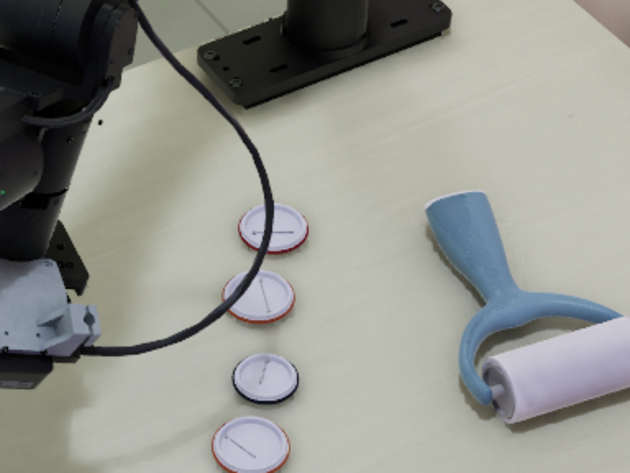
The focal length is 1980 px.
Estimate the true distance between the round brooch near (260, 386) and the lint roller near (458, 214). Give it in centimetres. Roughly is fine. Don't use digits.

Nineteen centimetres

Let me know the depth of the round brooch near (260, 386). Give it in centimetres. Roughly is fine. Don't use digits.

One hundred thirty-one centimetres

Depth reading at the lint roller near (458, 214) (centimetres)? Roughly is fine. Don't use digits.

One hundred thirty-nine centimetres

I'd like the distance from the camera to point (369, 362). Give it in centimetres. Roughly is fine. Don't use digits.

One hundred thirty-four centimetres

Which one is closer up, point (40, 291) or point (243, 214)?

Point (40, 291)

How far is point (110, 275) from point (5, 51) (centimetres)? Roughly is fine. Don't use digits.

Twenty-nine centimetres

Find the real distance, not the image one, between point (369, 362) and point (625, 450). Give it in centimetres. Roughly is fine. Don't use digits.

Eighteen centimetres

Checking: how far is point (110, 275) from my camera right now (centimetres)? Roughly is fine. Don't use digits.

One hundred thirty-nine centimetres

